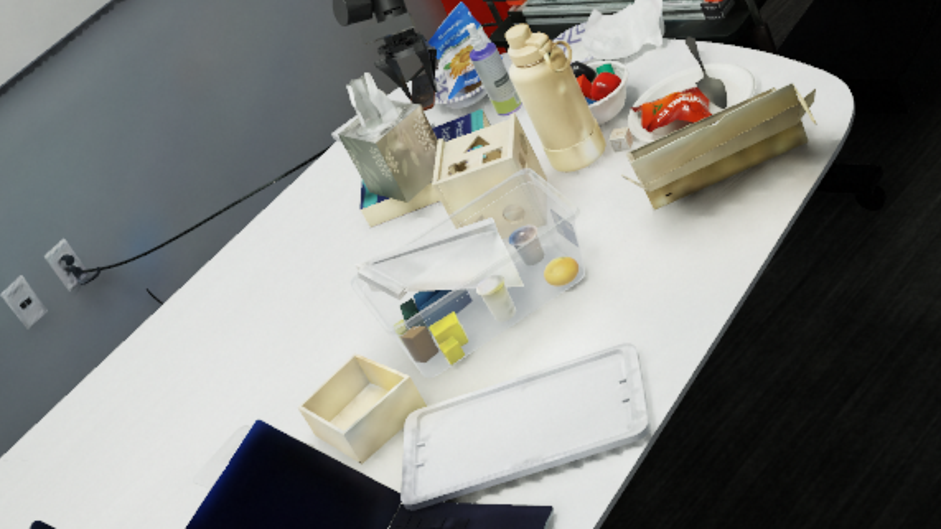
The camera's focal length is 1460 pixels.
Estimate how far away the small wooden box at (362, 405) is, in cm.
215.4
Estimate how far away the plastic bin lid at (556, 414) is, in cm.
197.7
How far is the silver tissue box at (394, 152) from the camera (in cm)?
264.2
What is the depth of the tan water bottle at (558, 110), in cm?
243.3
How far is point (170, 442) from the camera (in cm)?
226.4
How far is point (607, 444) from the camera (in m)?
1.84
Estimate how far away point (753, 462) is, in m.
2.82
